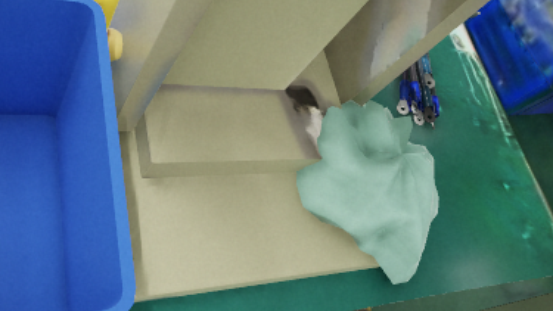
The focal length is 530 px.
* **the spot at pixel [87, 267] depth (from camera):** 30.2 centimeters
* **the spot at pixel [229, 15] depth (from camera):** 34.6 centimeters
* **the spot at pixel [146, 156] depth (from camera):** 38.6 centimeters
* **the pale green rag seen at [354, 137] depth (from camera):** 47.0 centimeters
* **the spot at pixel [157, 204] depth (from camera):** 39.6 centimeters
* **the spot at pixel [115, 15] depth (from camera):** 38.7 centimeters
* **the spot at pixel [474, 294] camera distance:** 162.6 centimeters
